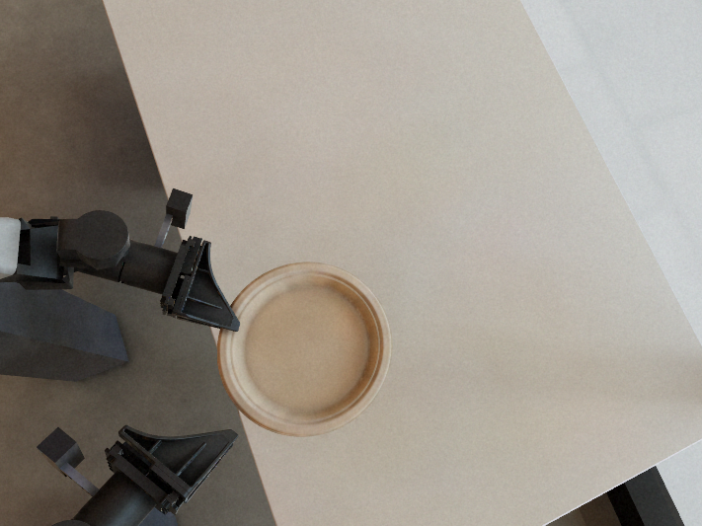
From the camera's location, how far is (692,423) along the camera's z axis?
955mm

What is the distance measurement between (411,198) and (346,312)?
1.030ft

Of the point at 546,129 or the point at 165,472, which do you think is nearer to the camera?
the point at 165,472

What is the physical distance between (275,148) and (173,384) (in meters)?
0.892

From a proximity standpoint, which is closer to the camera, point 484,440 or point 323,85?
point 484,440

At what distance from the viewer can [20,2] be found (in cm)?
186.2

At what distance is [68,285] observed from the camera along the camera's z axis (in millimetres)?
707

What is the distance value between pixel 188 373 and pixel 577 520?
119.5 cm

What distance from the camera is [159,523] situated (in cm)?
139.9

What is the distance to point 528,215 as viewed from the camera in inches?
40.26

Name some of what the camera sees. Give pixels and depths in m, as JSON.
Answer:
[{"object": "light brown plate", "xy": [337, 328], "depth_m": 0.779}]

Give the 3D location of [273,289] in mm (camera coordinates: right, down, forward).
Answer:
(-104, 36, 785)

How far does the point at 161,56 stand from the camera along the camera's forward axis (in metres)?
1.035

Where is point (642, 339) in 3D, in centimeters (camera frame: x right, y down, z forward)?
(52.7, 13.9, 98.4)

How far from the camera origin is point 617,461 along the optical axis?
93.0 cm

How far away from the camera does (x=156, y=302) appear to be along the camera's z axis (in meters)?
1.674

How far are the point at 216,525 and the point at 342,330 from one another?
3.392 feet

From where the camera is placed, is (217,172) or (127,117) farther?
(127,117)
